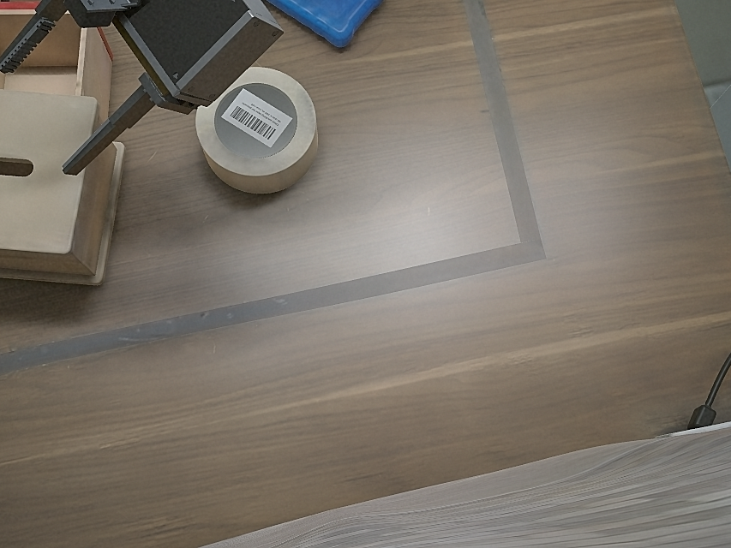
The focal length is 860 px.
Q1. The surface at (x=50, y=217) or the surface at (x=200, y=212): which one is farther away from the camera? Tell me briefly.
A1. The more distant is the surface at (x=200, y=212).

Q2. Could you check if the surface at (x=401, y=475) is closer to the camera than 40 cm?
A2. No

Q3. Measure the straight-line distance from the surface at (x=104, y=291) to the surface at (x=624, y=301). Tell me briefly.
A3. It's about 51.4 cm.

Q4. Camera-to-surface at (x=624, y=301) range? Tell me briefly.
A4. Depth: 85.4 cm.

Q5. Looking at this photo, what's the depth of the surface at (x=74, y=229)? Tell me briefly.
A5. Somewhere near 75.2 cm.

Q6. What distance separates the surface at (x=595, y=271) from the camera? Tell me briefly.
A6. Roughly 86.3 cm from the viewpoint.

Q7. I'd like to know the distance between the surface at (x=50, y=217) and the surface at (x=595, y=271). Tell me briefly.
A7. Approximately 51.8 cm.

